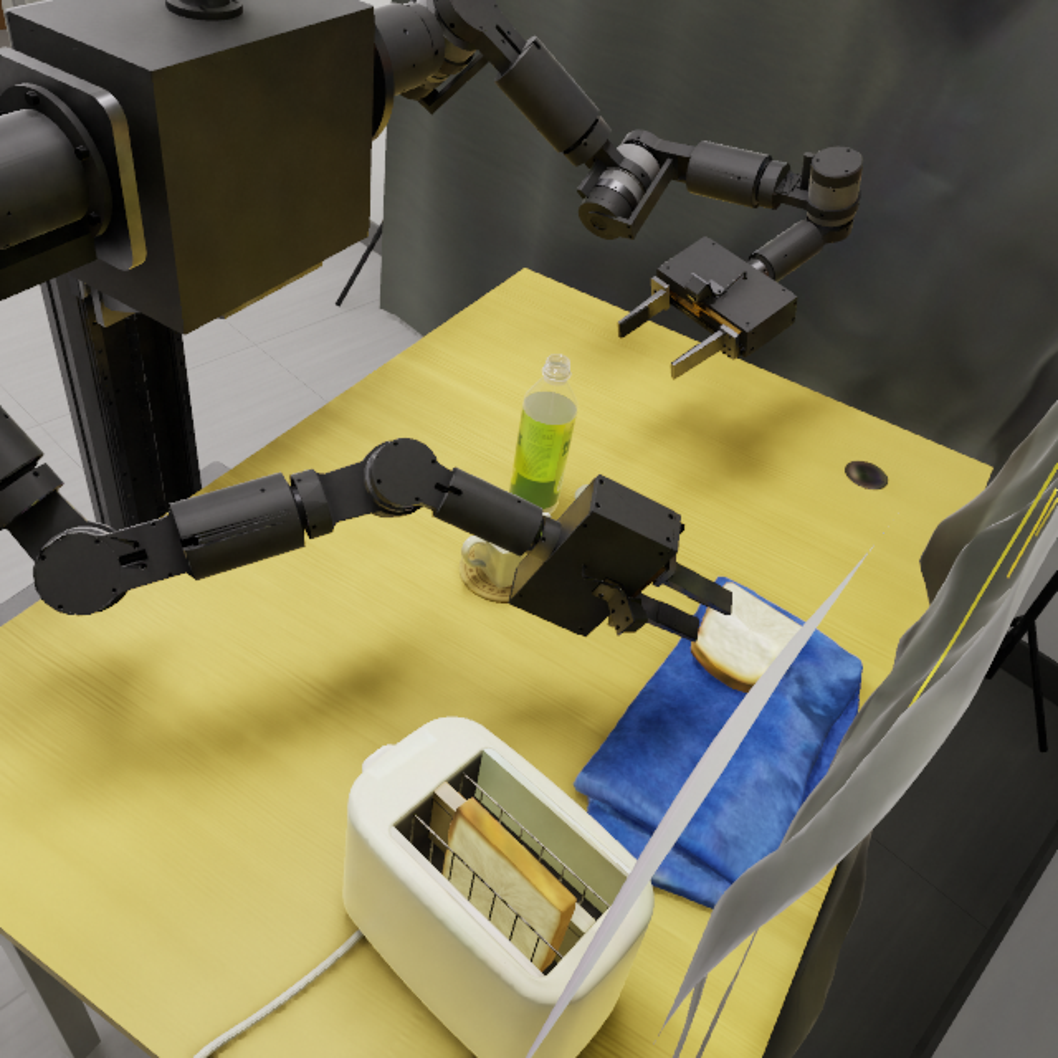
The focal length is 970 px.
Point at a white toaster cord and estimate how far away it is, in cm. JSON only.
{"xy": [339, 954], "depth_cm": 78.3}
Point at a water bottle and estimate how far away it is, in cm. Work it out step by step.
Pixel: (536, 465)
Endpoints: (519, 426), (571, 437)
Size in the image = √((571 - 519)² + (437 - 426)²) = 53 px
Actual size ≈ 6.1 cm
Depth = focal length · actual size / size in the image = 970 · 6.1 / 53 = 111.6 cm
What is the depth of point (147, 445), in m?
1.36
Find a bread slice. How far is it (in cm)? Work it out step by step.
Pixel: (523, 880)
Endpoints: (449, 829), (563, 939)
Size in the image = √((563 - 449)² + (939 - 829)²) = 158 px
Actual size ≈ 10.8 cm
Depth = focal length · actual size / size in the image = 970 · 10.8 / 158 = 66.3 cm
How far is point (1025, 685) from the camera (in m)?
2.13
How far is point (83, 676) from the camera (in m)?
0.95
